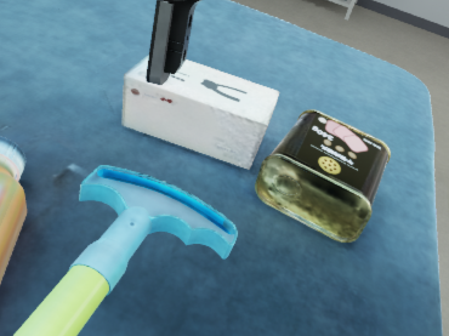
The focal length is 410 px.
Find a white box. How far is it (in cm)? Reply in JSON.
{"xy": [193, 98], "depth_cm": 34.8}
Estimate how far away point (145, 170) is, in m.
0.344
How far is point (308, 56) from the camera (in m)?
0.611
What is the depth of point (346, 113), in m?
0.507
